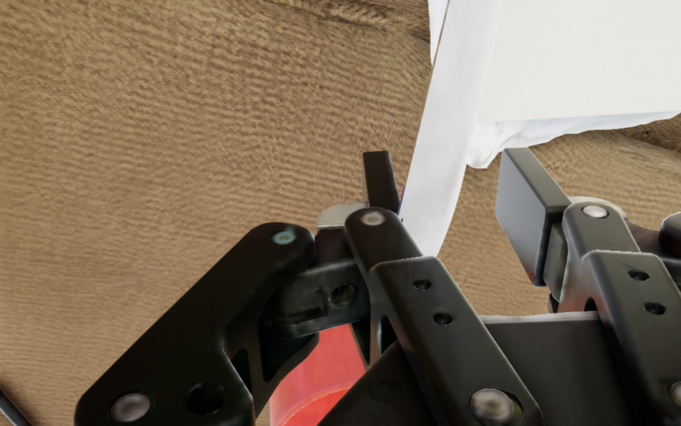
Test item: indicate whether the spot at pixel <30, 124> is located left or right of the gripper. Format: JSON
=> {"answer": "left"}
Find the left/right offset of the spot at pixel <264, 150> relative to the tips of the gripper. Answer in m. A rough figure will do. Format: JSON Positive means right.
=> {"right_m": -0.06}
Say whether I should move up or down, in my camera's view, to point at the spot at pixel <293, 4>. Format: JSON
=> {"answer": "up"}
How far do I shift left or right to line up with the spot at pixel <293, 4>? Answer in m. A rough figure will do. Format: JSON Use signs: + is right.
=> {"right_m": -0.05}
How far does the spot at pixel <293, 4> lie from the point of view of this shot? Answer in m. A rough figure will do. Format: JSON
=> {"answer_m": 0.27}
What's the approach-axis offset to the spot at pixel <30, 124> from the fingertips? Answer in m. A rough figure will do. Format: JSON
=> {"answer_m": 0.09}
